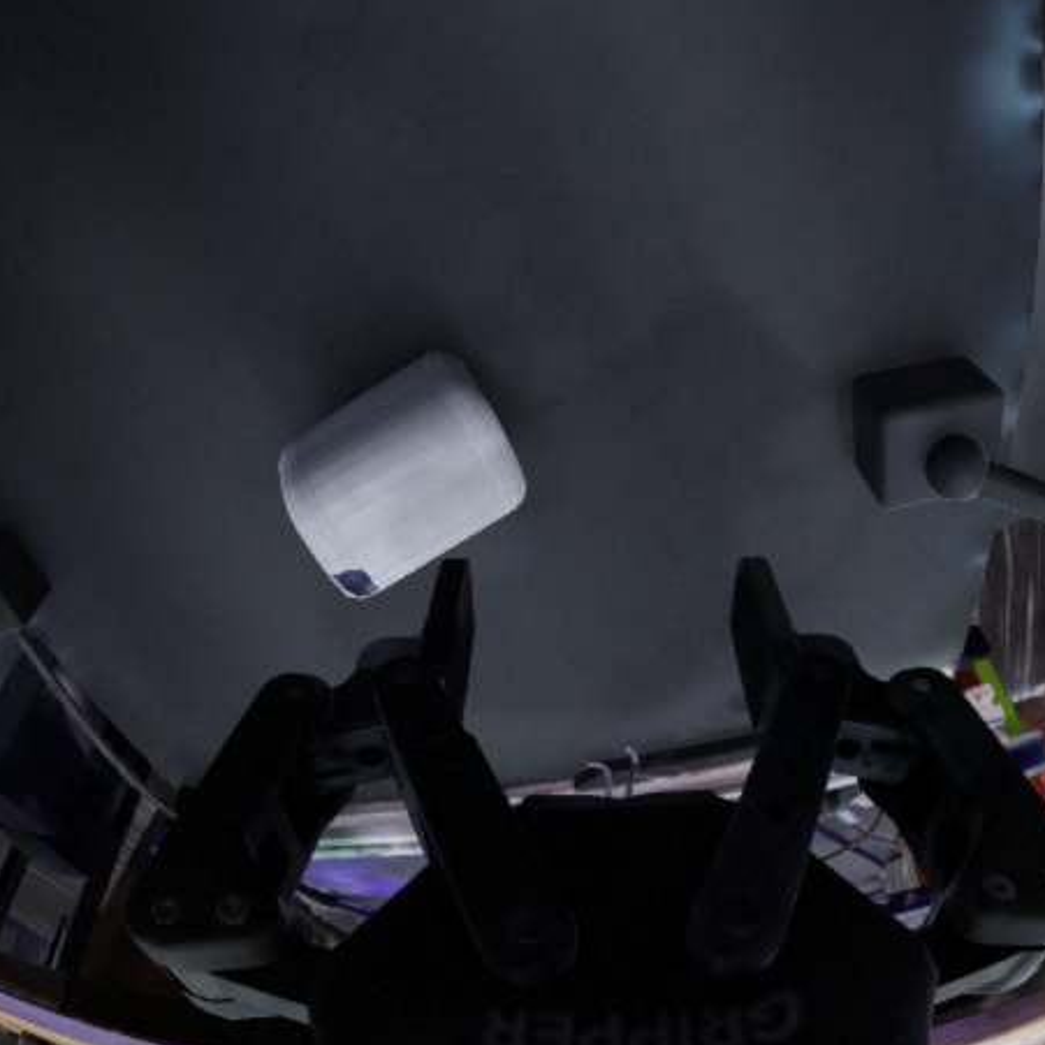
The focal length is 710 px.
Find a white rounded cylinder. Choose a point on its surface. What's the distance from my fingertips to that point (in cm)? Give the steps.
Where the fingertips would meet: at (603, 582), depth ≈ 17.1 cm
White rounded cylinder: at (390, 459), depth ≈ 22.9 cm
Ahead = object depth − fingertip depth = 22.9 − 17.1 = 5.8 cm
Right of the fingertips ≈ -6.8 cm
Down from the fingertips ≈ -3.3 cm
Straight-line distance = √(ahead² + right² + down²) = √(5.8² + (-6.8)² + (-3.3)²) = 9.5 cm
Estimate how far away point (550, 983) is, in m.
0.072
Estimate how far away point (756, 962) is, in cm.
6.9
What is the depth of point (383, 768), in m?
0.122
